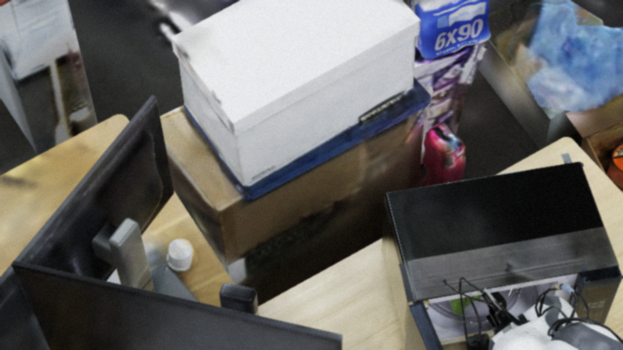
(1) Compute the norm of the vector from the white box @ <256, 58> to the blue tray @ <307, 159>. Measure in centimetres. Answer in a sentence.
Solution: distance from the white box @ <256, 58> to the blue tray @ <307, 159> is roughly 29 cm
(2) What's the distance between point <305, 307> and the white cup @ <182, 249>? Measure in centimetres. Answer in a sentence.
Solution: The distance from point <305, 307> to the white cup @ <182, 249> is 31 cm.
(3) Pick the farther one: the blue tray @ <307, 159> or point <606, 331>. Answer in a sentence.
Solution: In terms of distance to the camera, between the blue tray @ <307, 159> and point <606, 331> the larger belongs to the blue tray @ <307, 159>.
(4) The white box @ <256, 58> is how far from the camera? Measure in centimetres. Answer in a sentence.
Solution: The white box @ <256, 58> has a depth from the camera of 280 cm.
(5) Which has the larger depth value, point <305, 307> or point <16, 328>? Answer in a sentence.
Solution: Between point <16, 328> and point <305, 307>, the one that lies farther from the camera is point <305, 307>.
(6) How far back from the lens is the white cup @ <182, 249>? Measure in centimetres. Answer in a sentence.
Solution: The white cup @ <182, 249> appears at a camera distance of 277 cm.
